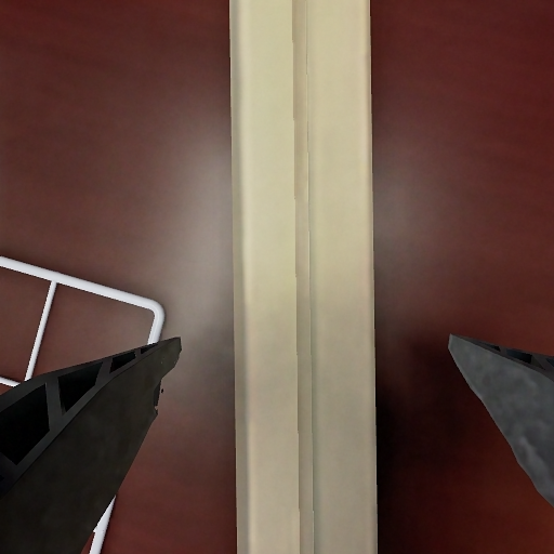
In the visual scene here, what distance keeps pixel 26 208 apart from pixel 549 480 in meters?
0.202

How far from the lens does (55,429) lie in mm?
60

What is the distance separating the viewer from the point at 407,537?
0.531 ft

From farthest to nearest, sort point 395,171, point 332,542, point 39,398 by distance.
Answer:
point 395,171
point 332,542
point 39,398

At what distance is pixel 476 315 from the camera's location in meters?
0.160

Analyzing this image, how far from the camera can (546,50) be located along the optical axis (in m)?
0.159

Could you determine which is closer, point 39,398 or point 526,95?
point 39,398

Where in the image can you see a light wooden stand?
[307,119]

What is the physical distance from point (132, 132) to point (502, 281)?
17.1 cm

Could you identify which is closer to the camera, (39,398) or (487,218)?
(39,398)

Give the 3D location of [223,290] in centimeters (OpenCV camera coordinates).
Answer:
(-2.3, 0.6, 16.6)

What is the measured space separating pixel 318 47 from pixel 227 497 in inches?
7.31

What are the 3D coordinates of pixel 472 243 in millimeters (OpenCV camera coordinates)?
(82, -14, 160)

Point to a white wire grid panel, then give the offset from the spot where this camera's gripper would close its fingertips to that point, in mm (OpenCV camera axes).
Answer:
(158, 326), offset (-61, 2, 51)

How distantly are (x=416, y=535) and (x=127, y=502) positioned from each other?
0.125m

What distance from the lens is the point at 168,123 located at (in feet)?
0.547

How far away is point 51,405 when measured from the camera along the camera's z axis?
2.61 inches

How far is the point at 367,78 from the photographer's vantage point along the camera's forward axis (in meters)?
0.141

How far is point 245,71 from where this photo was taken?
5.63 inches
